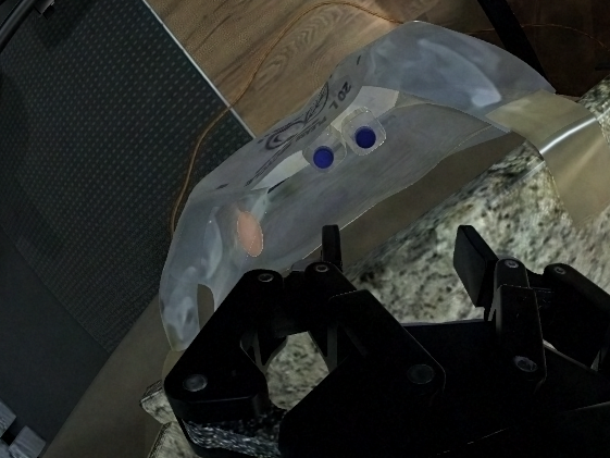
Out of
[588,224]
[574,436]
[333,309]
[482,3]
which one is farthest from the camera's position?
[482,3]

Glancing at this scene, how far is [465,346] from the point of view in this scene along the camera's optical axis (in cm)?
8.3

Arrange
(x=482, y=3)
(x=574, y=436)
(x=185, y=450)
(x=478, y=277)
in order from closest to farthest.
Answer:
(x=574, y=436)
(x=478, y=277)
(x=185, y=450)
(x=482, y=3)

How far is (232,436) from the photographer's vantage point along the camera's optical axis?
72 mm

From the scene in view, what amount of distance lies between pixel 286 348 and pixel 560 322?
0.558 ft

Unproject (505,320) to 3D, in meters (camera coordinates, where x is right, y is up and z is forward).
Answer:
(0.052, -0.025, 0.082)

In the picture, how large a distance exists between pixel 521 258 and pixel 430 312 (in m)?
0.067

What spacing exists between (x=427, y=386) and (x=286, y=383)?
0.204 meters

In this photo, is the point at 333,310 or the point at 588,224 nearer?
the point at 333,310

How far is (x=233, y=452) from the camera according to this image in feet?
0.255

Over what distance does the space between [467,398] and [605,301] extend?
66mm

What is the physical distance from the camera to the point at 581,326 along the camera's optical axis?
3.66 inches

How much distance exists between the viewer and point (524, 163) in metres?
0.175

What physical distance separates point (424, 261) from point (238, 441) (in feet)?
0.510

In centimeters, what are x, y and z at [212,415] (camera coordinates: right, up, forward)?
(-2.1, -4.1, 7.1)

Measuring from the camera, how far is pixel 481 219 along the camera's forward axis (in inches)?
7.30

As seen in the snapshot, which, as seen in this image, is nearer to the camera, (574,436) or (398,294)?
(574,436)

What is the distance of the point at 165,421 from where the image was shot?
290mm

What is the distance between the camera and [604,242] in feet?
0.597

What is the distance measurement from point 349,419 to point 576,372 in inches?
2.31

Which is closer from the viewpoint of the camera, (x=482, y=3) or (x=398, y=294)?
(x=398, y=294)

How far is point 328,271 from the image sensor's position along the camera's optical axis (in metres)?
0.118

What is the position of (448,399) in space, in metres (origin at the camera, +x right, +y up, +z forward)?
(0.031, -0.038, 0.069)
